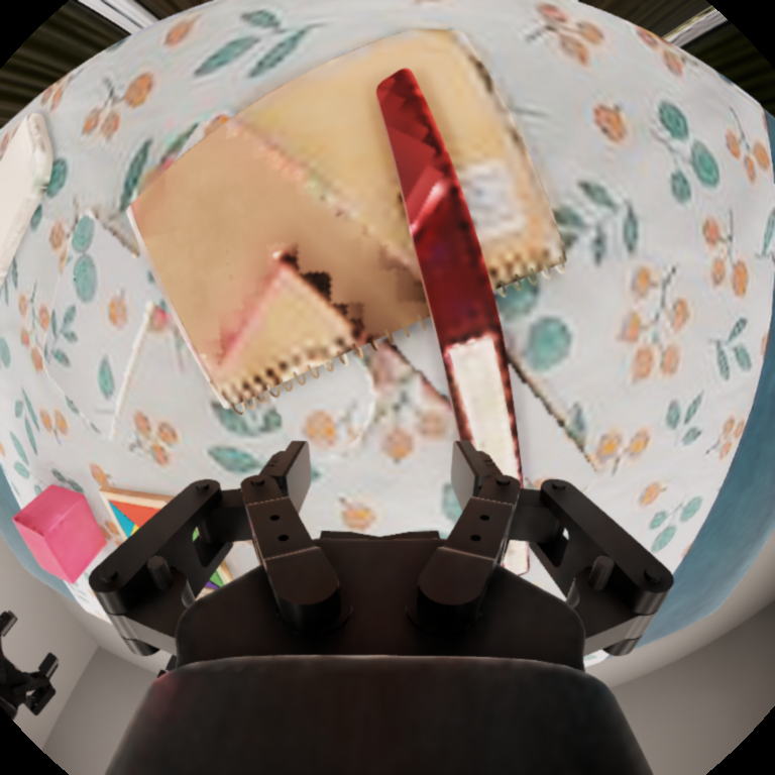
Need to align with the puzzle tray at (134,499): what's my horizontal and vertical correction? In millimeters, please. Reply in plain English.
You'd go 209 mm to the left and 76 mm down.

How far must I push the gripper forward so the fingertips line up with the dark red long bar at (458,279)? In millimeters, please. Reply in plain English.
Close to 14 mm.

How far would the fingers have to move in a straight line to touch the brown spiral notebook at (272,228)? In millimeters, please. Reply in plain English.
It measures 126 mm.

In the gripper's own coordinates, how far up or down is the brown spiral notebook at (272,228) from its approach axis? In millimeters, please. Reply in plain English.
The up/down move of the end effector in its own frame that lines it up with the brown spiral notebook at (272,228) is 109 mm up.

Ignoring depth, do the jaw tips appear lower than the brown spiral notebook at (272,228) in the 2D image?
Yes.

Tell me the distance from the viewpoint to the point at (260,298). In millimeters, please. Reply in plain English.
Roughly 167 mm.

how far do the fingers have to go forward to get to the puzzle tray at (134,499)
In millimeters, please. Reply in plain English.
Around 62 mm forward.

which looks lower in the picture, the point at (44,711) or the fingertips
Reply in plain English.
The point at (44,711) is lower in the picture.

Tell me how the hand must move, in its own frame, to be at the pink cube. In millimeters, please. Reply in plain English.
About 304 mm to the left, 122 mm down and 42 mm forward.

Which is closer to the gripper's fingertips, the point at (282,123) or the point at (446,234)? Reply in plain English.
The point at (446,234) sits closer.

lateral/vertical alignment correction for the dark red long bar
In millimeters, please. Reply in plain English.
Jog 35 mm to the right and 81 mm up.

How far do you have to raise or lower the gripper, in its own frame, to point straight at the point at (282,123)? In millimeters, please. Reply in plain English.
The up/down offset of the point at (282,123) from the tool axis, in the end effector's frame, is 167 mm up.

